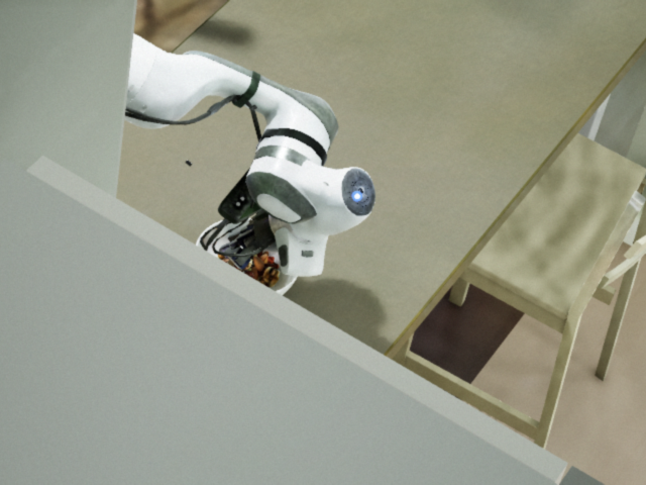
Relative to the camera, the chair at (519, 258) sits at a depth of 3.68m.
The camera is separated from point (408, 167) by 3.38m.
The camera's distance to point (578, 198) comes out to 3.81m.
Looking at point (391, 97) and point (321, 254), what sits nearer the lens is point (321, 254).
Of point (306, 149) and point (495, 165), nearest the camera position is point (306, 149).
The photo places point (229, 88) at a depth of 2.86m.
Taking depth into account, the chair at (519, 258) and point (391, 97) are 0.42m apart.
